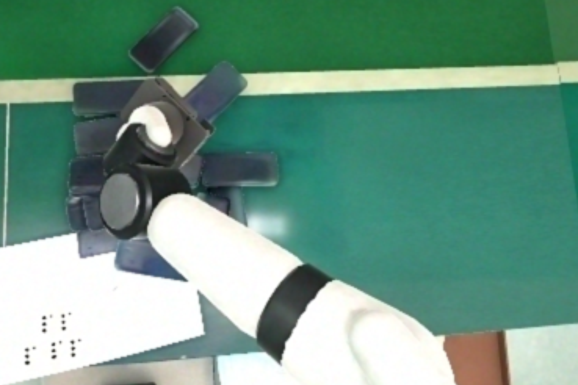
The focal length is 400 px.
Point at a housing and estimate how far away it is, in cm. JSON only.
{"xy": [174, 27], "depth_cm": 65.7}
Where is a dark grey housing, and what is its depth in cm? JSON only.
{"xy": [243, 171], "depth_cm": 62.0}
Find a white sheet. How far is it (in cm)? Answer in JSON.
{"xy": [111, 307], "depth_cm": 57.8}
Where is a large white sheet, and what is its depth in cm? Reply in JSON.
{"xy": [39, 257], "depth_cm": 58.2}
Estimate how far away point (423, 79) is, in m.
0.68
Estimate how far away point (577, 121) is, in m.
0.70
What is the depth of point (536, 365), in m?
1.39
